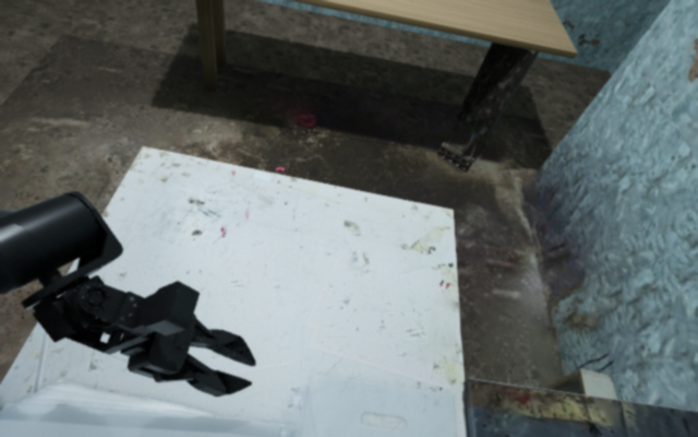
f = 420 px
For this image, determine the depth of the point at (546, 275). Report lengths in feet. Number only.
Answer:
6.2
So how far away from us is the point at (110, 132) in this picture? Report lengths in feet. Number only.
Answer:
6.6
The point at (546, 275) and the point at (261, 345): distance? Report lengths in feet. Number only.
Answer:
5.1
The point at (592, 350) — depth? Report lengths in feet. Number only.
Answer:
5.0
